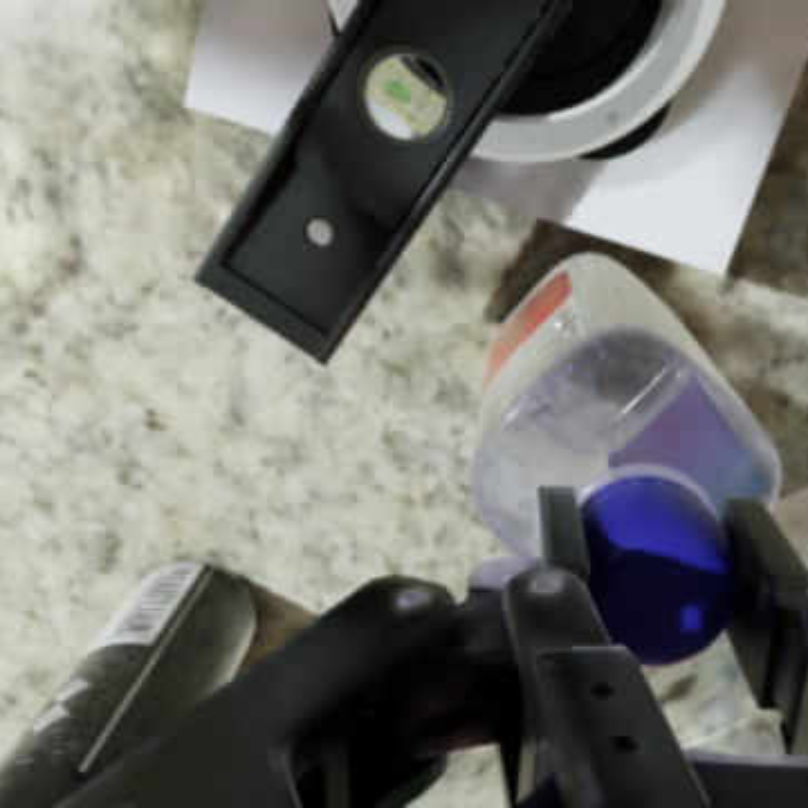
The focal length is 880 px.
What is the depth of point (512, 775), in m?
0.12
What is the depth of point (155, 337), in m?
0.33
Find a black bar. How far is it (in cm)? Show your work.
Location: (485, 48)
Edges: (305, 87), (448, 185)
Apparent span = sqrt((448 - 305)^2 + (185 - 87)^2) = 173 px
Physical span: about 3.9 cm
Depth = focal length * physical span / apparent span = 880 * 3.9 / 173 = 19.8 cm
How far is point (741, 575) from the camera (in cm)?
15.2
